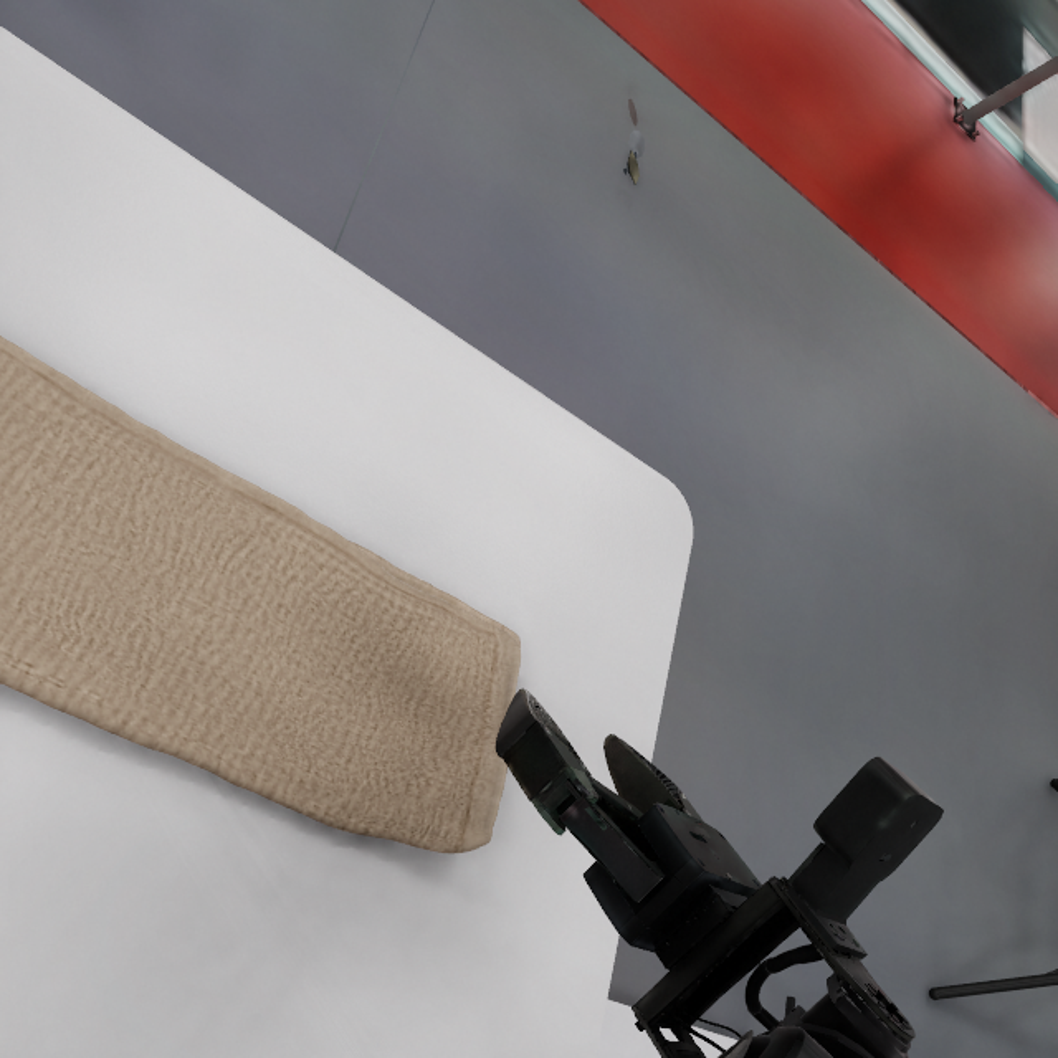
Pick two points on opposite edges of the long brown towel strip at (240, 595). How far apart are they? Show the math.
Actual size ≈ 16.7 cm
Endpoints: (152, 750), (292, 505)
Apparent size = sqrt((292 - 152)^2 + (750 - 505)^2) = 282 px
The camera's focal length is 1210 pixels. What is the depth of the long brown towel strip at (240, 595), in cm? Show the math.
Distance = focal length * actual size / apparent size = 1210 * 16.7 / 282 = 71.7 cm
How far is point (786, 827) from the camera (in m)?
2.111
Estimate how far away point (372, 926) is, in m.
0.708
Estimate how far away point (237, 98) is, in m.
1.809
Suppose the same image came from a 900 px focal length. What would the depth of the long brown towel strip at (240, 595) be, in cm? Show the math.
Distance = focal length * actual size / apparent size = 900 * 16.7 / 282 = 53.3 cm
